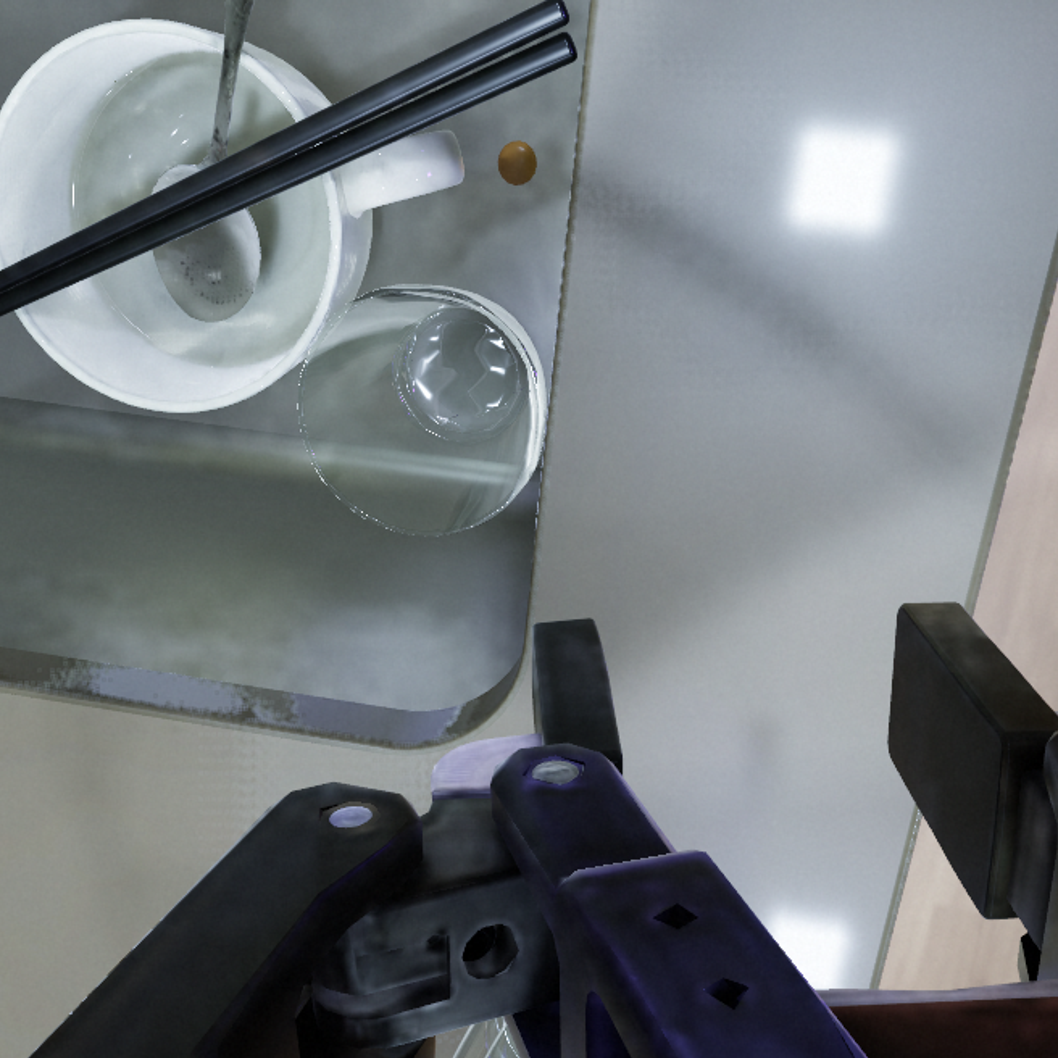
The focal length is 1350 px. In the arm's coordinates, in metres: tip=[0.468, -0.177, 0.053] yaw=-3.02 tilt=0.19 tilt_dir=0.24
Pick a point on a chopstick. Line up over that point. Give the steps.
Chopstick: pixel (521, 24)
Going straight down, the gripper lands at: (741, 421)
Gap right in the image: about -0.059 m
Gap up in the image: about 0.077 m
Image right, in the arm's axes = (cos(yaw), sin(yaw)) = (cos(-3.02), sin(-3.02)) = (-0.993, -0.121)
Image up, in the arm's axes = (-sin(yaw), cos(yaw)) = (0.121, -0.993)
Move = gap right * image right + gap up * image up = -0.059 * (-0.993, -0.121) + 0.077 * (0.121, -0.993) = (0.068, -0.069) m
Target = tip + move = (0.468, -0.177) + (0.068, -0.069) = (0.536, -0.246) m
Length of the move = sqrt(0.068^2 + (-0.069)^2) = 0.097 m
Lined up to begin with (within 0.02 m)? 0.097 >= 0.02, so no
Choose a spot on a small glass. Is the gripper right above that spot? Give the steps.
Small glass: pixel (389, 405)
Going straight down, the gripper lands at: (741, 421)
Gap right in the image: about -0.115 m
Gap up in the image: about -0.038 m
Image right, in the arm's axes = (cos(yaw), sin(yaw)) = (cos(-3.02), sin(-3.02)) = (-0.993, -0.121)
Image up, in the arm's axes = (-sin(yaw), cos(yaw)) = (0.121, -0.993)
Move = gap right * image right + gap up * image up = -0.115 * (-0.993, -0.121) + (-0.038) * (0.121, -0.993) = (0.110, 0.052) m
Target = tip + move = (0.468, -0.177) + (0.110, 0.052) = (0.578, -0.125) m
Length of the move = sqrt(0.110^2 + 0.052^2) = 0.122 m
Lined up (within 0.02 m)? 0.122 >= 0.02, so no
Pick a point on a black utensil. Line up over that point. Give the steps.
Black utensil: pixel (233, 197)
Going straight down, the gripper lands at: (741, 421)
Gap right in the image: about -0.142 m
Gap up in the image: about 0.035 m
Image right, in the arm's axes = (cos(yaw), sin(yaw)) = (cos(-3.02), sin(-3.02)) = (-0.993, -0.121)
Image up, in the arm's axes = (-sin(yaw), cos(yaw)) = (0.121, -0.993)
Move = gap right * image right + gap up * image up = -0.142 * (-0.993, -0.121) + 0.035 * (0.121, -0.993) = (0.145, -0.018) m
Target = tip + move = (0.468, -0.177) + (0.145, -0.018) = (0.613, -0.195) m
Length of the move = sqrt(0.145^2 + (-0.018)^2) = 0.146 m
Lined up to begin with (within 0.02 m)? 0.146 >= 0.02, so no
